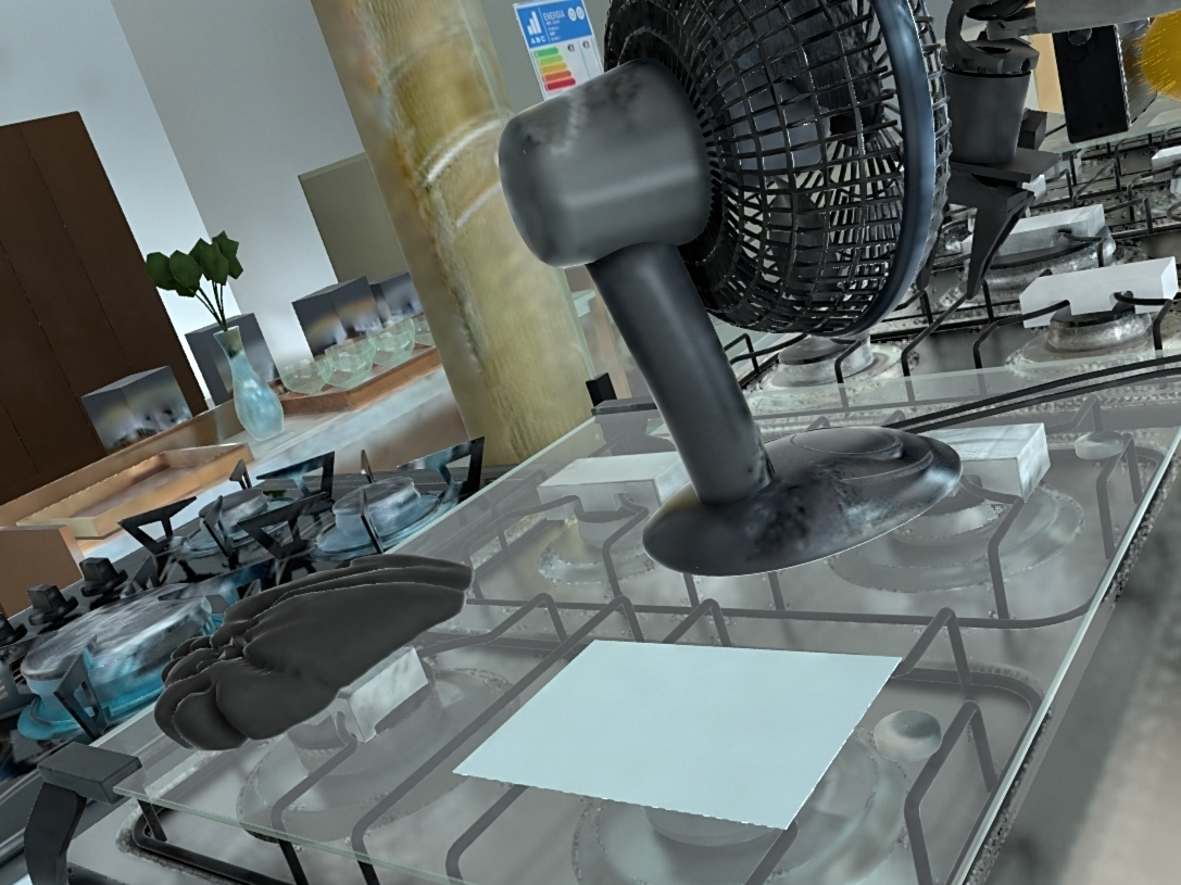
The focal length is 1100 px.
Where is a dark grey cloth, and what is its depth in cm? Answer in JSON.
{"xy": [261, 670], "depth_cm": 46.6}
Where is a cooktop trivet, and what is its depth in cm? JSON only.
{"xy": [146, 541], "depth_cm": 104.8}
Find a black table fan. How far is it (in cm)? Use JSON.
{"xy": [641, 201], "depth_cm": 42.2}
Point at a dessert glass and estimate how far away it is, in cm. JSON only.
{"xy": [342, 369], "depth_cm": 221.4}
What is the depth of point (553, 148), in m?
0.41
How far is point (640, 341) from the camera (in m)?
0.47
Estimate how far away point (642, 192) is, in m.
0.42
